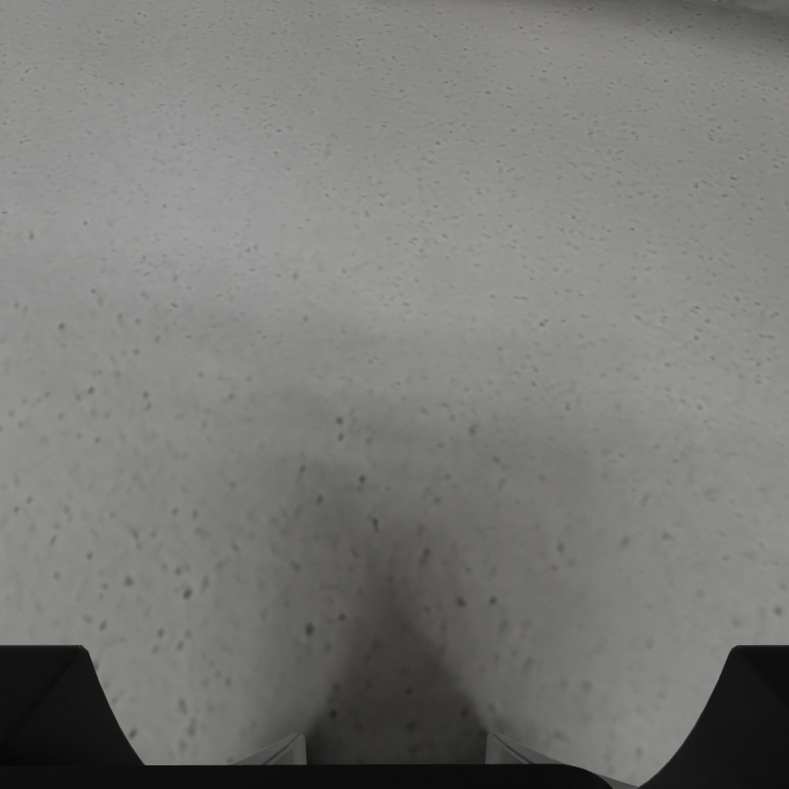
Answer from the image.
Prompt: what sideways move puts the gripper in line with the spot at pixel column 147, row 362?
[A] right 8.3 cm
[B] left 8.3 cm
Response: [B]

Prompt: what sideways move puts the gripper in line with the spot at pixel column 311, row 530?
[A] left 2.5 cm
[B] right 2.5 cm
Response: [A]

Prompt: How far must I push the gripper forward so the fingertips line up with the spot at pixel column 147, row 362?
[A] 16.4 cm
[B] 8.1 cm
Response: [B]

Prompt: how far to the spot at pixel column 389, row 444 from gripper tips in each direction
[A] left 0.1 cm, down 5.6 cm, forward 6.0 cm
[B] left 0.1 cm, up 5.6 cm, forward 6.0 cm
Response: [B]

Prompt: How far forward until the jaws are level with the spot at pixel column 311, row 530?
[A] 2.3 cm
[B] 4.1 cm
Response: [B]

